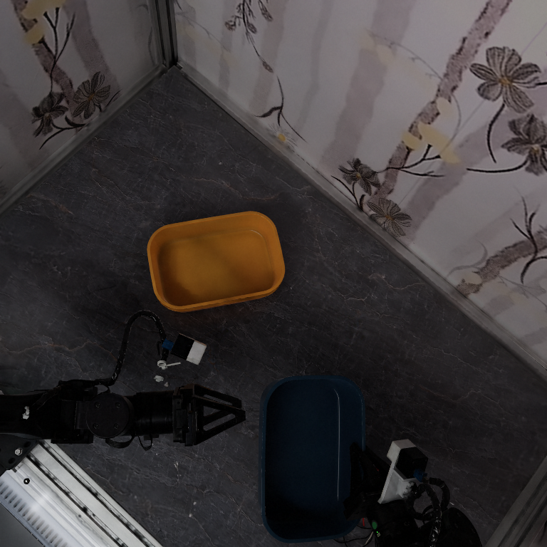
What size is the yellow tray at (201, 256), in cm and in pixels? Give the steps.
Physical size ≈ 24.6 cm
Edges: (150, 271), (281, 247)
Size in pixels = √((281 - 150)² + (271 - 247)²) = 133 px
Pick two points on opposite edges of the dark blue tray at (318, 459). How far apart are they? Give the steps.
Physical size ≈ 24.7 cm
Edges: (311, 375), (311, 542)
Size in pixels = 542 - 375 = 167 px
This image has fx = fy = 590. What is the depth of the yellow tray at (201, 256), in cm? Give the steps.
Distance from the camera = focal length · physical size / size in pixels = 590 · 24.6 / 133 = 109.1 cm
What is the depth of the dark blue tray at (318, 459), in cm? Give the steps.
Distance from the camera = focal length · physical size / size in pixels = 590 · 24.7 / 167 = 87.3 cm
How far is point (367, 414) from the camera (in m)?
1.127
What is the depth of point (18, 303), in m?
1.116
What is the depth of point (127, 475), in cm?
105.6
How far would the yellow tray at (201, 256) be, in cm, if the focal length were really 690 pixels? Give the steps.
Distance from the camera = focal length · physical size / size in pixels = 690 · 24.6 / 133 = 127.6 cm
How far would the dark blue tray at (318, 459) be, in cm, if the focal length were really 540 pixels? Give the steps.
Distance from the camera = focal length · physical size / size in pixels = 540 · 24.7 / 167 = 79.9 cm
